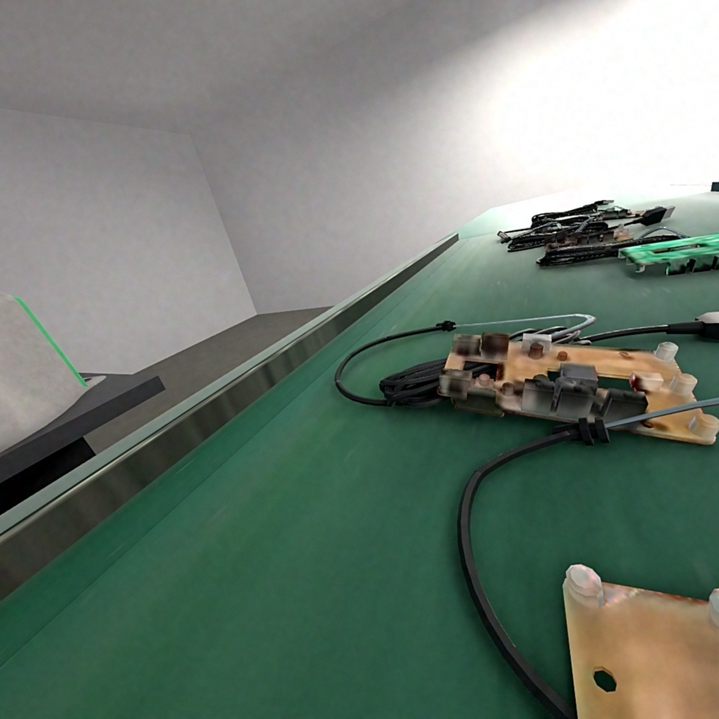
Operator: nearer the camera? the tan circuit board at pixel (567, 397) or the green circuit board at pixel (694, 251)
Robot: tan circuit board
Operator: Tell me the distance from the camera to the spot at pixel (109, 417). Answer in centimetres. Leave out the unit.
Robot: 19.8
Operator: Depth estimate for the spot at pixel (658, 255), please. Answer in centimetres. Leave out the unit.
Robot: 20.8
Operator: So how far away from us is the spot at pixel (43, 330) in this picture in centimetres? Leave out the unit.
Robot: 21.6
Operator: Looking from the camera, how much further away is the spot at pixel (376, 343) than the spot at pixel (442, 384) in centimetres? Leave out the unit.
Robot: 8.3
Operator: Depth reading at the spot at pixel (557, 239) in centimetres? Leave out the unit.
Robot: 35.5
